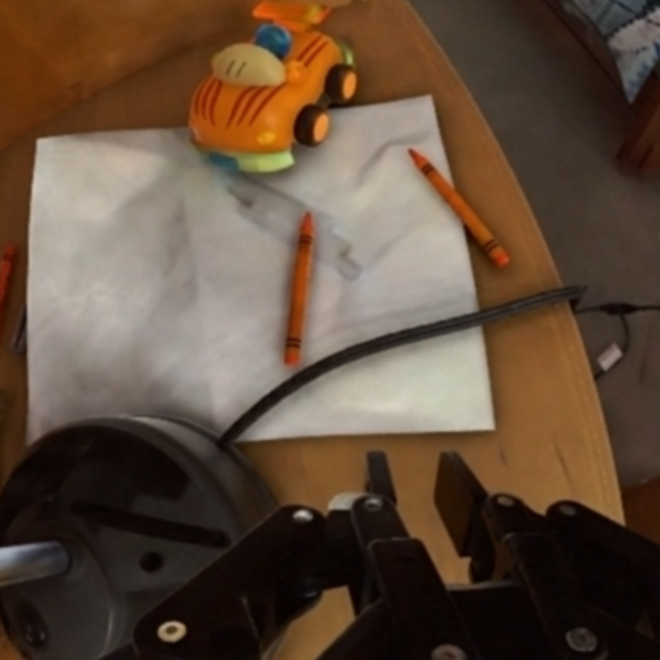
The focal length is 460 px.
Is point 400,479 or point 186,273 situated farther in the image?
point 186,273

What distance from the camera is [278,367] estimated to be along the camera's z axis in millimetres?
244

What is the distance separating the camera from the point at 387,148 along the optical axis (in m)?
0.28

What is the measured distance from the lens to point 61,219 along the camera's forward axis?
26.6 centimetres

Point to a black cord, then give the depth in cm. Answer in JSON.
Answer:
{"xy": [405, 337], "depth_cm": 22.0}

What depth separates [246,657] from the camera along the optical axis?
0.199 ft

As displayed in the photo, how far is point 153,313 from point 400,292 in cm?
14.5

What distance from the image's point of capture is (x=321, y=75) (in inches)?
10.59

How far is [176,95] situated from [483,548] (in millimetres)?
366

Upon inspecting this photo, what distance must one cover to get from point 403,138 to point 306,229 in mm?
88

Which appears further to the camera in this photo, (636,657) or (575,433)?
(575,433)

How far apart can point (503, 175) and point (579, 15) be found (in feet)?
3.92

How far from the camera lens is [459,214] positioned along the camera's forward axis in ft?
0.82

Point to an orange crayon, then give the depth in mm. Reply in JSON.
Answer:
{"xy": [494, 249], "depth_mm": 240}

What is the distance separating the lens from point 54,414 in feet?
0.83

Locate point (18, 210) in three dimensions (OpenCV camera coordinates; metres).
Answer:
(-0.258, -0.112, 0.324)

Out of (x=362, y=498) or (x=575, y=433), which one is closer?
(x=362, y=498)

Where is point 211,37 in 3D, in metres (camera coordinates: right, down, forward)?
(-0.094, -0.255, 0.338)

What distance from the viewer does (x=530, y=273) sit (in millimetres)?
243

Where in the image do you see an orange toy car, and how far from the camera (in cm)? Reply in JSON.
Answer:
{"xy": [254, 97], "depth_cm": 24.5}
